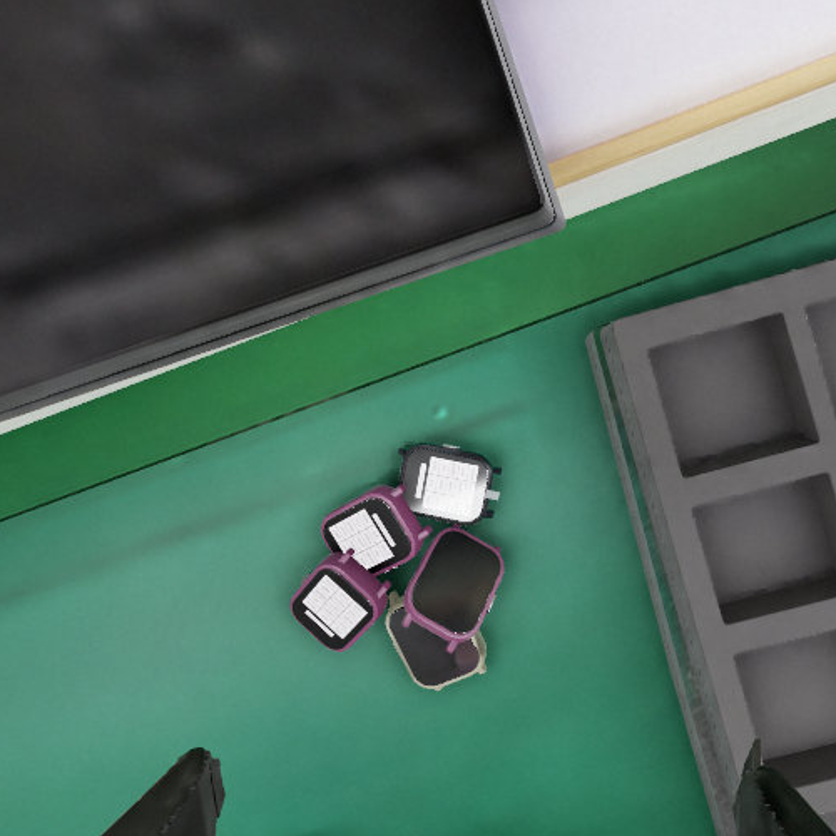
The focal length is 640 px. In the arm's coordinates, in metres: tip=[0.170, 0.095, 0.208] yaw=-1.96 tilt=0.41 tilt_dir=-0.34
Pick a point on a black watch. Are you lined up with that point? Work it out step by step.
Black watch: at (460, 482)
Where the gripper would land: (502, 492)
Gap right in the picture ≈ -0.022 m
Gap up in the picture ≈ 0.007 m
Picture right, in the arm's axes = (cos(yaw), sin(yaw)) = (cos(-1.96), sin(-1.96)) = (-0.379, -0.925)
Picture up, in the arm's axes = (-sin(yaw), cos(yaw)) = (0.925, -0.379)
Move = gap right · picture right + gap up · picture up = -0.022 · (-0.379, -0.925) + 0.007 · (0.925, -0.379) = (0.015, 0.018) m
New position = tip + move = (0.170, 0.095) + (0.015, 0.018) = (0.185, 0.113) m
Distance to move = √(0.015² + 0.018²) = 0.023 m
Lined up (within 0.02 m)? 0.023 ≥ 0.02, so no
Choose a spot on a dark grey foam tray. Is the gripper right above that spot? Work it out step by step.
Dark grey foam tray: at (676, 667)
Where the gripper would land: (502, 492)
Gap right in the picture ≈ 0.088 m
Gap up in the picture ≈ -0.077 m
Picture right, in the arm's axes = (cos(yaw), sin(yaw)) = (cos(-1.96), sin(-1.96)) = (-0.379, -0.925)
Picture up, in the arm's axes = (-sin(yaw), cos(yaw)) = (0.925, -0.379)
Move = gap right · picture right + gap up · picture up = 0.088 · (-0.379, -0.925) + (-0.077) · (0.925, -0.379) = (-0.105, -0.052) m
New position = tip + move = (0.170, 0.095) + (-0.105, -0.052) = (0.065, 0.043) m
Distance to move = √((-0.105)² + (-0.052)²) = 0.117 m
Lined up (within 0.02 m)? 0.117 ≥ 0.02, so no
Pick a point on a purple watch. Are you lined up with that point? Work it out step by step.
Purple watch: at (345, 614)
Where the gripper would land: (502, 492)
Gap right in the picture ≈ -0.077 m
Gap up in the picture ≈ -0.061 m
Picture right, in the arm's axes = (cos(yaw), sin(yaw)) = (cos(-1.96), sin(-1.96)) = (-0.379, -0.925)
Picture up, in the arm's axes = (-sin(yaw), cos(yaw)) = (0.925, -0.379)
Move = gap right · picture right + gap up · picture up = -0.077 · (-0.379, -0.925) + (-0.061) · (0.925, -0.379) = (-0.027, 0.094) m
New position = tip + move = (0.170, 0.095) + (-0.027, 0.094) = (0.143, 0.189) m
Distance to move = √((-0.027)² + 0.094²) = 0.098 m
Lined up (within 0.02 m)? 0.098 ≥ 0.02, so no
